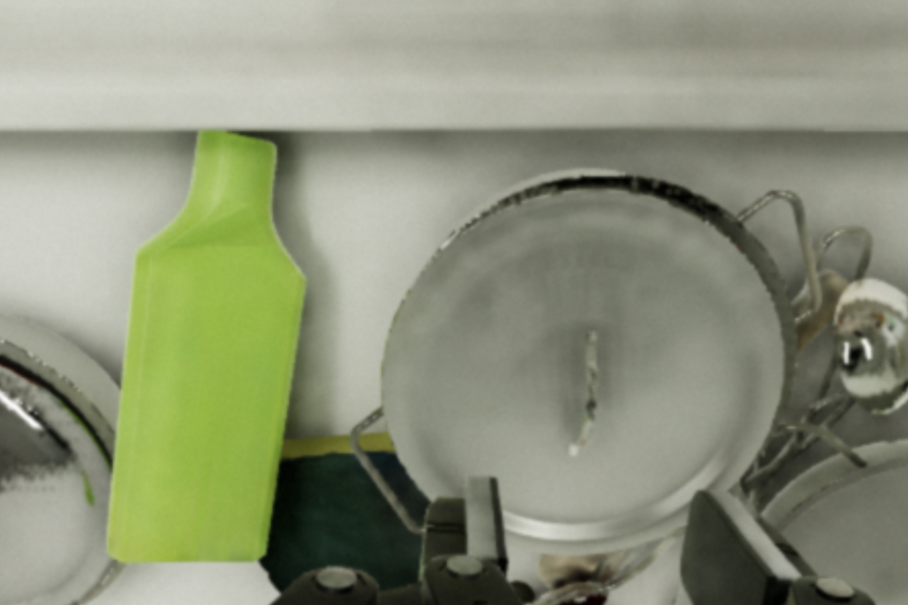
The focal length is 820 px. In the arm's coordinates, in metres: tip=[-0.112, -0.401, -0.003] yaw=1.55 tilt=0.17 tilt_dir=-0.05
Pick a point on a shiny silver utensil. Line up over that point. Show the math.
Shiny silver utensil: at (868, 364)
Spot straight below the gripper: (564, 425)
Offset right in the image ≈ 0.079 m
Offset up in the image ≈ 0.018 m
Image right, in the arm's axes = (cos(yaw), sin(yaw)) = (cos(1.55), sin(1.55)) = (0.021, 1.000)
Image up, in the arm's axes = (-sin(yaw), cos(yaw)) = (-1.000, 0.021)
Move = offset right × image right + offset up × image up = 0.079 × (0.021, 1.000) + 0.018 × (-1.000, 0.021) = (-0.016, 0.079) m
Goal = tip + move = (-0.112, -0.401) + (-0.016, 0.079) = (-0.128, -0.322) m
Length of the move = √((-0.016)² + 0.079²) = 0.081 m
Lined up to begin with (within 0.02 m)? 0.081 ≥ 0.02, so no
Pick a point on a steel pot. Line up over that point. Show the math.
Steel pot: at (562, 181)
Spot straight below the gripper: (564, 425)
Offset right in the image ≈ -0.008 m
Offset up in the image ≈ 0.060 m
Image right, in the arm's axes = (cos(yaw), sin(yaw)) = (cos(1.55), sin(1.55)) = (0.021, 1.000)
Image up, in the arm's axes = (-sin(yaw), cos(yaw)) = (-1.000, 0.021)
Move = offset right × image right + offset up × image up = -0.008 × (0.021, 1.000) + 0.060 × (-1.000, 0.021) = (-0.060, -0.007) m
Goal = tip + move = (-0.112, -0.401) + (-0.060, -0.007) = (-0.172, -0.408) m
Length of the move = √((-0.060)² + (-0.007)²) = 0.060 m
Lined up to begin with (within 0.02 m)? 0.060 ≥ 0.02, so no
